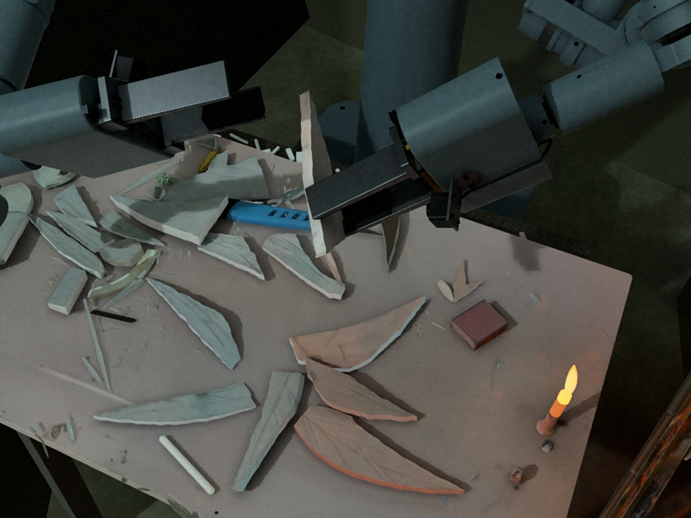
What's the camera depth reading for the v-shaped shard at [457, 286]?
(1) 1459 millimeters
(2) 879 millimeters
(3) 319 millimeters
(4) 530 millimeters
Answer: (2)
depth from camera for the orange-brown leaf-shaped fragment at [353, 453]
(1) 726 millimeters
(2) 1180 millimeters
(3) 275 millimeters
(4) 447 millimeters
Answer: (1)
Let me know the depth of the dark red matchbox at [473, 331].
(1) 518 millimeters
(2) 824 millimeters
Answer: (2)
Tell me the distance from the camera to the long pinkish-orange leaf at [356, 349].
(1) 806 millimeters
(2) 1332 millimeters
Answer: (1)
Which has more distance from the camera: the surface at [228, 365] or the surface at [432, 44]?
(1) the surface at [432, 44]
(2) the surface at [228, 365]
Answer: (1)
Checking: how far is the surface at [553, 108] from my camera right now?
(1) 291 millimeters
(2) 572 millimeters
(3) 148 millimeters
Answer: (2)
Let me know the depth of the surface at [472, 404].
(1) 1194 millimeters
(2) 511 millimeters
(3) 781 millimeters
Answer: (3)
